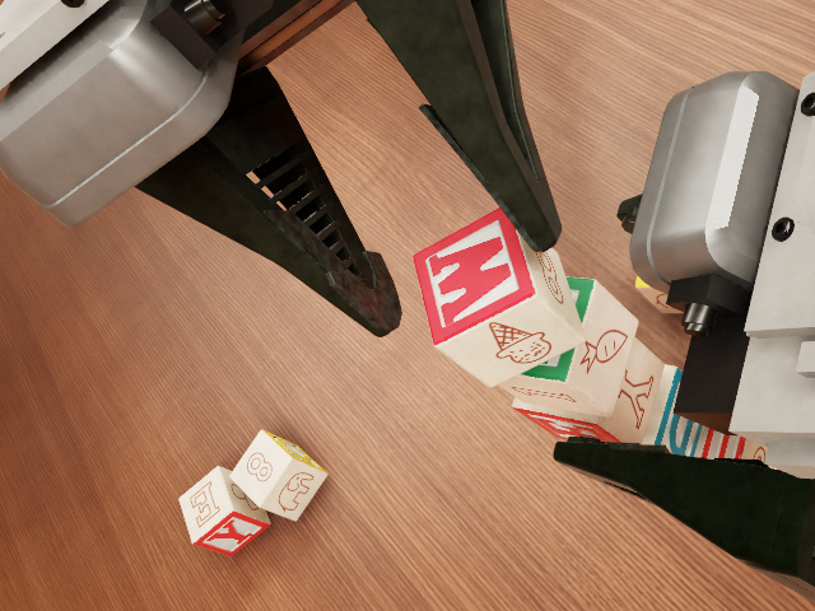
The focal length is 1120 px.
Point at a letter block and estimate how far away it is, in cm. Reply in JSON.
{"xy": [228, 507], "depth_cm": 56.3}
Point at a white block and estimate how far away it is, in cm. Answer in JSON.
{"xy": [264, 467], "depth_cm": 55.9}
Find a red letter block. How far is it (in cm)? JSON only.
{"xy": [504, 301], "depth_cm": 27.2}
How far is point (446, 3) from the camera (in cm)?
23.1
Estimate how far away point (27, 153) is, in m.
0.192
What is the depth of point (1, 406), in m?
0.765
